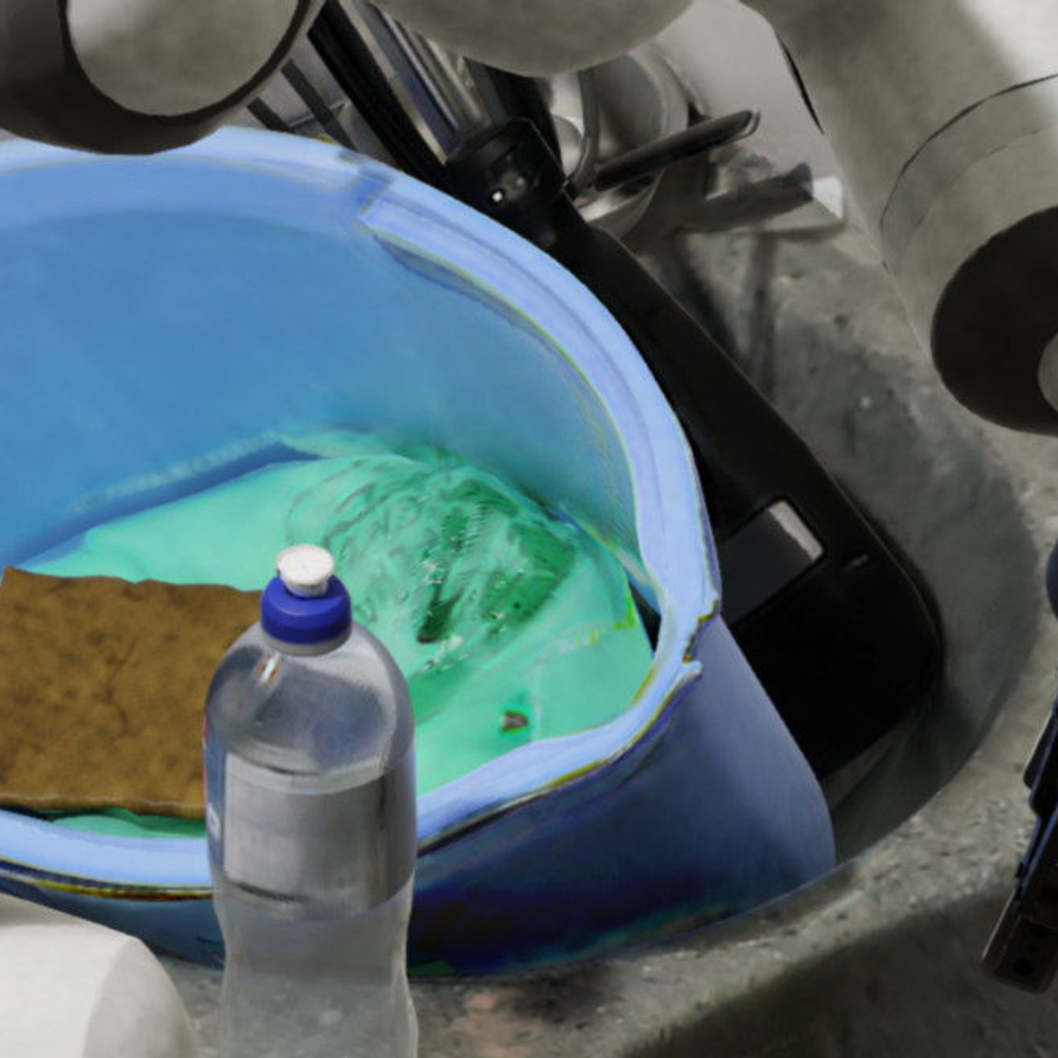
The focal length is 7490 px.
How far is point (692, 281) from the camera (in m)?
2.85
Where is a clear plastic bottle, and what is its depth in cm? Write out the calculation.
Location: (287, 993)
Edges: (212, 894), (412, 891)
Apparent span = √((412 − 212)² + (894 − 891)²) = 200 px
Actual span ≈ 6.4 cm
Distance = focal length × actual span / apparent span = 7490 × 6.4 / 200 = 239.7 cm
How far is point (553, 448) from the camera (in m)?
2.65
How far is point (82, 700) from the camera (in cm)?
263.8
